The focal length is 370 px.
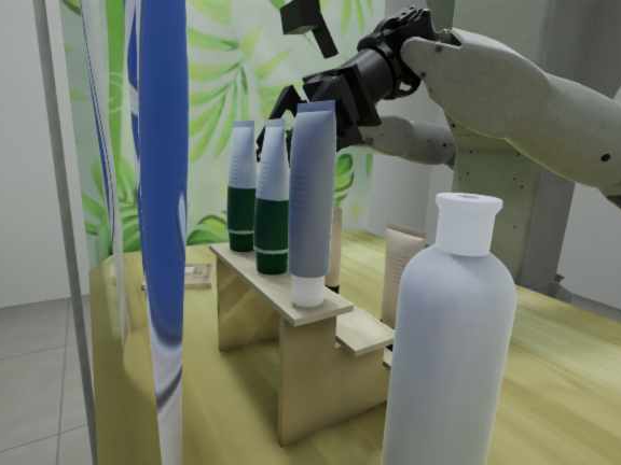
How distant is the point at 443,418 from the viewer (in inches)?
7.61

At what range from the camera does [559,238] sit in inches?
28.86

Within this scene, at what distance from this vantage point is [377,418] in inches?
12.54

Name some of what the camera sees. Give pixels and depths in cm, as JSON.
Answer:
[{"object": "tall white bottle", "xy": [427, 395], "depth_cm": 19.5}, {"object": "grey-blue cleanser tube", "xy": [308, 235], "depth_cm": 24.1}, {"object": "wooden tiered shelf", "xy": [339, 378], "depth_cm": 30.0}]

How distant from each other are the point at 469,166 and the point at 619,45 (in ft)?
1.141

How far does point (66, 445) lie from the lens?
3.904ft

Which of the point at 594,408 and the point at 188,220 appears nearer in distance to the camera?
the point at 594,408

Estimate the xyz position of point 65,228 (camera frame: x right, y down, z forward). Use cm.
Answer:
(-48.4, -0.8, 74.3)

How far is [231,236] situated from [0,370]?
175.6 cm

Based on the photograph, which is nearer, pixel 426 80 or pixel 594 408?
pixel 594 408

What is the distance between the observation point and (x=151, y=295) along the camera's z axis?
11.1cm

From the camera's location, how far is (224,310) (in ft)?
1.316

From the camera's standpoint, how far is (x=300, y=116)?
0.241 m

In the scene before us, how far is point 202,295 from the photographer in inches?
21.84

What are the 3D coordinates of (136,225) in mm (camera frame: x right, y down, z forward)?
(-354, -15, 762)

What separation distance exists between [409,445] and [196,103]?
28.72 inches

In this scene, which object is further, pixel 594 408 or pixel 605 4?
pixel 605 4

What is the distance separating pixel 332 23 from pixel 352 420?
0.843 metres
